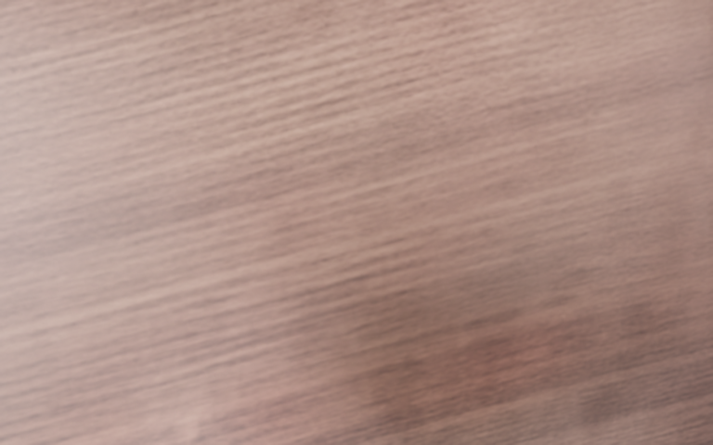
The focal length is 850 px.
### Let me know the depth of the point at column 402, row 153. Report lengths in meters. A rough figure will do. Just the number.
0.16

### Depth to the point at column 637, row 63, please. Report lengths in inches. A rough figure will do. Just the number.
7

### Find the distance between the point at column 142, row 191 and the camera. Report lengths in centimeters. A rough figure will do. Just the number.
16

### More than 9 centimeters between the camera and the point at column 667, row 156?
Yes

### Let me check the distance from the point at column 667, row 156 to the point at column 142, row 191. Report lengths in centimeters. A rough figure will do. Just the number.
10

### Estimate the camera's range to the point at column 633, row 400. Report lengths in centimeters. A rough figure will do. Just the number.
19

